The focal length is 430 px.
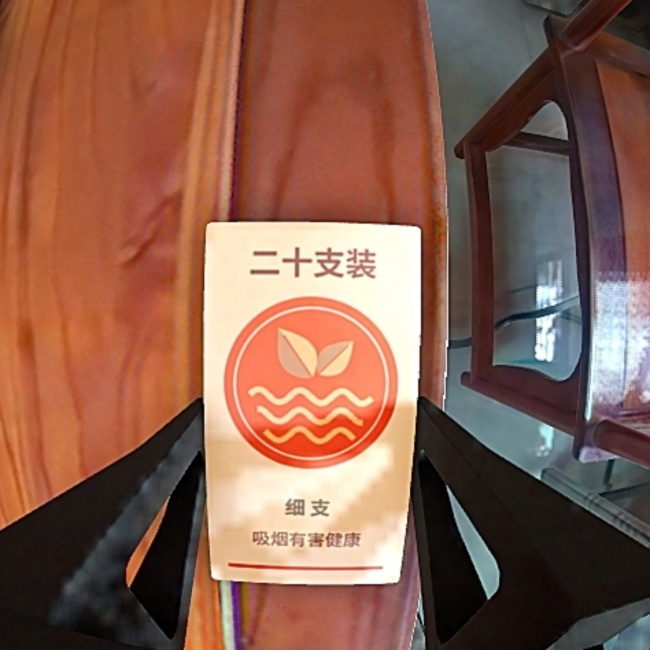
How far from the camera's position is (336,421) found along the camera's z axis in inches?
4.19

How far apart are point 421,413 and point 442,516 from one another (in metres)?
0.026

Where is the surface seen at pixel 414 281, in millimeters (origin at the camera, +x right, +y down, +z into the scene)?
(23, -11, 107)

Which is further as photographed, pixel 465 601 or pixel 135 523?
pixel 465 601

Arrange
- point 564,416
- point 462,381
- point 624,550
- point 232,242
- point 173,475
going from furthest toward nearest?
point 462,381 → point 564,416 → point 232,242 → point 173,475 → point 624,550

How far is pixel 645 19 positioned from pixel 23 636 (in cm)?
162.5

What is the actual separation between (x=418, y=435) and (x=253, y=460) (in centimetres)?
4.3

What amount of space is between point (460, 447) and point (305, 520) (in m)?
0.050

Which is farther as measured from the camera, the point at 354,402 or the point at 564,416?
the point at 564,416

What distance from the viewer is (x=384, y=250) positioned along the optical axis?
0.106 meters

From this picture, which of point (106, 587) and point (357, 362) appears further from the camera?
point (357, 362)

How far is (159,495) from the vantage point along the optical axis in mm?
72

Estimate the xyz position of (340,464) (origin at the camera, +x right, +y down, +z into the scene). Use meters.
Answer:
(0.004, 0.036, 0.107)

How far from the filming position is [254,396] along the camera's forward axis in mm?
105

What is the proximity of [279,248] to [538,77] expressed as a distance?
0.615 m

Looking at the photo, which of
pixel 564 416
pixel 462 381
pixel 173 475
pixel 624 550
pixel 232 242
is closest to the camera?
pixel 624 550

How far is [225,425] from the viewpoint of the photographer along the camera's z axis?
105mm

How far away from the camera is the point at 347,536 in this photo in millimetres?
107

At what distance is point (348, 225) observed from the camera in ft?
0.348

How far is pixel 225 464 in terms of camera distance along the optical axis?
0.105m

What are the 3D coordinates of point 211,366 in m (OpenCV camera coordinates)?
(-0.028, 0.010, 0.105)

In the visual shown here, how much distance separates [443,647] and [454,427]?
1.96 inches

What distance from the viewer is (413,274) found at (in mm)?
107
